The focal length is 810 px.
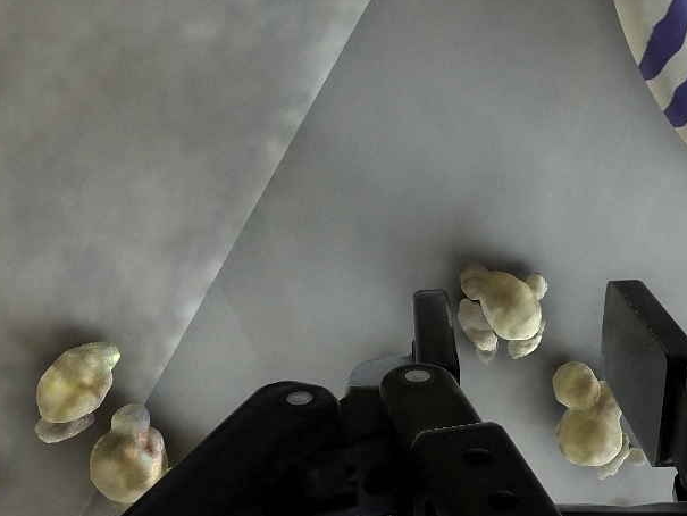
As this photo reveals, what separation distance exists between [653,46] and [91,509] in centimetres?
18.5

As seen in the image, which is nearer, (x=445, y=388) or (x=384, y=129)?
(x=445, y=388)

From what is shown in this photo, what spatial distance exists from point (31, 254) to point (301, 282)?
66mm

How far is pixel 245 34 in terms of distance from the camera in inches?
7.06

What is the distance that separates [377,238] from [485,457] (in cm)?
10.5

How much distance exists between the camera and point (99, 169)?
19.0 cm

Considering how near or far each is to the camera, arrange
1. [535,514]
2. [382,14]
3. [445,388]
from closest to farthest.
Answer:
1. [535,514]
2. [445,388]
3. [382,14]

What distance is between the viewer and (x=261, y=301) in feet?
0.662

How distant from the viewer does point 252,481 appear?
4.05 inches

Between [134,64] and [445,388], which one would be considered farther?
[134,64]

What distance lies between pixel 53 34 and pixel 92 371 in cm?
7.8

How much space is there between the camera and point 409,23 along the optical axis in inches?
7.06

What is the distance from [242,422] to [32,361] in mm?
114

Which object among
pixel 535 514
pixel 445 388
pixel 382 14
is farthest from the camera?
pixel 382 14

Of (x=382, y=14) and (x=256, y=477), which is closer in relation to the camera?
(x=256, y=477)

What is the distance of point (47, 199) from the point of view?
19.3 cm

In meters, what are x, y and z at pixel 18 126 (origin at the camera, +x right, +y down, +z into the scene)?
(-0.075, -0.030, 0.188)

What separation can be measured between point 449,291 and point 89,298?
0.090 m

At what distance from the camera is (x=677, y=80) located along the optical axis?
0.146 meters

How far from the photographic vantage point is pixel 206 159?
18.8cm

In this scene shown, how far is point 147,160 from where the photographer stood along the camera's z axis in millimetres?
189

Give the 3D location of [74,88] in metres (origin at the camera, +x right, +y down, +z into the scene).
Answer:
(-0.061, -0.038, 0.184)

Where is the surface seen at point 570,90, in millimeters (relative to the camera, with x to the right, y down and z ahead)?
(50, -37, 183)
